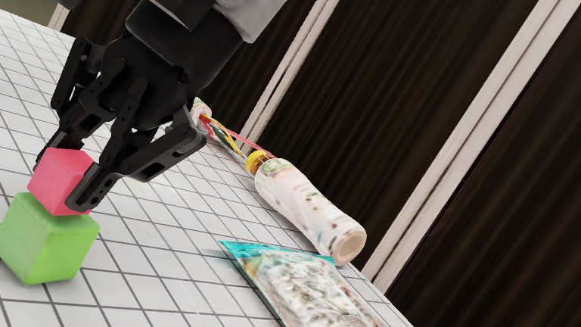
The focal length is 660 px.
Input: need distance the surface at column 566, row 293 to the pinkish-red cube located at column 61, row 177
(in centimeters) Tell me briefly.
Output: About 100.6cm.
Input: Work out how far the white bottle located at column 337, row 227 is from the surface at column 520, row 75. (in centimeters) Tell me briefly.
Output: Best guess: 53.4cm.
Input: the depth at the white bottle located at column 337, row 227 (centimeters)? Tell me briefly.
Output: Maybe 81.9cm.
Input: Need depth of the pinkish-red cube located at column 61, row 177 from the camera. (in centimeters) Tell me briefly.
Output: I'd estimate 46.3cm.
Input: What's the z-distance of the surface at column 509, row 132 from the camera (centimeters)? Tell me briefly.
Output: 117.1cm from the camera.
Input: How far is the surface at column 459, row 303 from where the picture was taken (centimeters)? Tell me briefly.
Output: It's roughly 123.5cm from the lens.
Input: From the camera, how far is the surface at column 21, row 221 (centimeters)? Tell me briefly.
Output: Approximately 47.6cm.
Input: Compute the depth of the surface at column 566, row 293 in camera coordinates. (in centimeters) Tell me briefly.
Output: The depth is 118.7cm.
